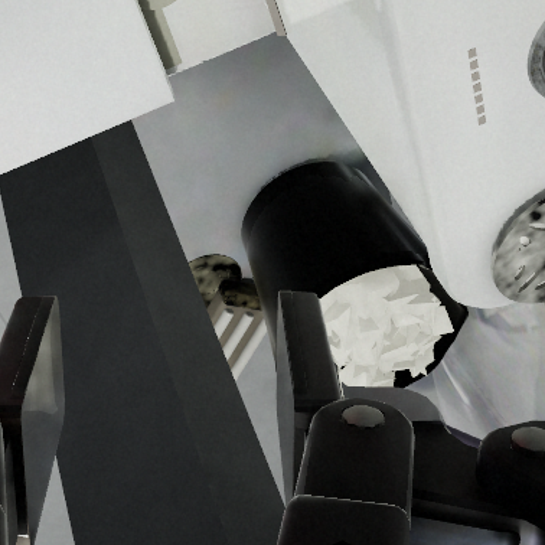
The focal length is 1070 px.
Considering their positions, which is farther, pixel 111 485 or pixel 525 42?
pixel 111 485

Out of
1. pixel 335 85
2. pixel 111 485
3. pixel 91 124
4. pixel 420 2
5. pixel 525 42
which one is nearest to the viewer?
pixel 420 2

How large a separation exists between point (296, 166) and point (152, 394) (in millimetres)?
794

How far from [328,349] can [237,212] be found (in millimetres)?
1412

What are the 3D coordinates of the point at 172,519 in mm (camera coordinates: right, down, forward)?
(-67, 164, 718)

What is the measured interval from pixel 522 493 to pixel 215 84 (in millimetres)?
1310

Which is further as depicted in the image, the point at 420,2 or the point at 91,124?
the point at 91,124

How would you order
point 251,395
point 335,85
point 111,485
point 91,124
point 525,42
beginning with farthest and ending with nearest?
point 251,395
point 91,124
point 111,485
point 335,85
point 525,42

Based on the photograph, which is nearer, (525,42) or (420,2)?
(420,2)

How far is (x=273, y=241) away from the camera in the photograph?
145.5 centimetres

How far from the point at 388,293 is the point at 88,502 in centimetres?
68.1

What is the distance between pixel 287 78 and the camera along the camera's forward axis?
1.424 meters

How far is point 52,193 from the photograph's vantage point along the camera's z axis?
98.7cm

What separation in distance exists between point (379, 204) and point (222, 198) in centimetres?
22.5

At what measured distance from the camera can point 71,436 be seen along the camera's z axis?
2.662 feet

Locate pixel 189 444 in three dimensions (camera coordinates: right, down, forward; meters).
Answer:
(-0.057, 0.119, 0.742)

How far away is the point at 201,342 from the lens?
89.1cm

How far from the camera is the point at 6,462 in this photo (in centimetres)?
12.9

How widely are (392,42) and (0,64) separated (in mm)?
399

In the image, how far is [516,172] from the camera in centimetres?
56.5

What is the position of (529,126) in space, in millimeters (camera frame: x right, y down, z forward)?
(129, -74, 545)

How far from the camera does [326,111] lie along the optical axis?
1.483 m

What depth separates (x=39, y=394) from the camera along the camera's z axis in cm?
14.6
